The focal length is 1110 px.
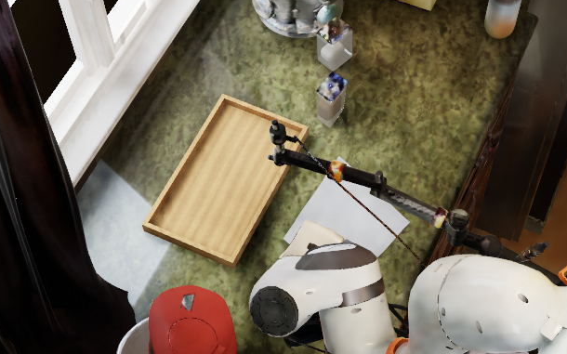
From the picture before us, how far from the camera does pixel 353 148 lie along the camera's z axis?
2.060 meters

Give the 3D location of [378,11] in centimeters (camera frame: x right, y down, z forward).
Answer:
(19.1, -33.2, 222.4)

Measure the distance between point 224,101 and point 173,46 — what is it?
0.570 feet

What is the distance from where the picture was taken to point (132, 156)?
6.772ft

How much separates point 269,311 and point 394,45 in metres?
0.883

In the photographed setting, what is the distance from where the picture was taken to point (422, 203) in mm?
1696

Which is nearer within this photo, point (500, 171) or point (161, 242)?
point (161, 242)

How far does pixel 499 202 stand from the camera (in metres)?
2.833

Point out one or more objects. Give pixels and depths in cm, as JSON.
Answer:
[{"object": "bottle", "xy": [499, 5], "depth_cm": 209.0}, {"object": "wooden tray wall", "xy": [161, 232], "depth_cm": 195.2}]

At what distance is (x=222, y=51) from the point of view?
7.164ft

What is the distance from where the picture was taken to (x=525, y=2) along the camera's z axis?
222.6 cm

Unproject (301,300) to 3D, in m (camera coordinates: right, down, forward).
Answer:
(0.024, 0.161, 1.440)

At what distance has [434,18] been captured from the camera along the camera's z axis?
2.212 meters

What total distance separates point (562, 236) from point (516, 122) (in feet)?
1.907

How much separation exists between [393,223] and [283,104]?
0.328 m

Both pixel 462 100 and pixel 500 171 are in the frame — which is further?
pixel 500 171

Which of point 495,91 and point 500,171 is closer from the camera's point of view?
point 495,91

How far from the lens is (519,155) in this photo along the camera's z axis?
8.624ft
